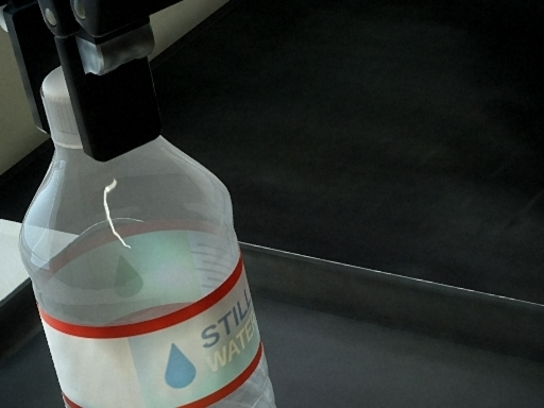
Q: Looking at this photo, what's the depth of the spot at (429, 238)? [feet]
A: 8 feet
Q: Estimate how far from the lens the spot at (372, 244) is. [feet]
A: 8 feet
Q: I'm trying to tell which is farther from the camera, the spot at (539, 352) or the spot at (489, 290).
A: The spot at (489, 290)
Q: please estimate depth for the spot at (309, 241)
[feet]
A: 8 feet
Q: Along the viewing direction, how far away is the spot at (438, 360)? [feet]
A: 3 feet
